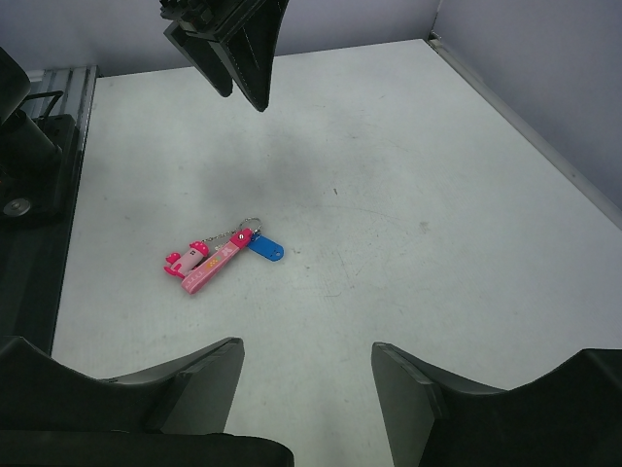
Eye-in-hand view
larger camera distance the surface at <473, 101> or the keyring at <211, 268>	the surface at <473, 101>
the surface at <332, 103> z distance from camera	55 cm
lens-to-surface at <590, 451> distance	4 cm
